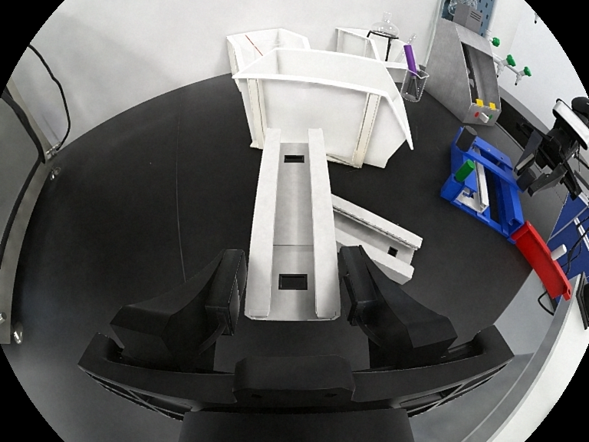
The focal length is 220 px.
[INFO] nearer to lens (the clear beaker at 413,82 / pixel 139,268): Pixel 139,268
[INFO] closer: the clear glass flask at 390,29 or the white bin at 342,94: The white bin
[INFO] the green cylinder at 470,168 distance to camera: 0.197 meters
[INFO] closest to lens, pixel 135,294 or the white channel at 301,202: The white channel at 301,202
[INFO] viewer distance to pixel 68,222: 0.236 meters
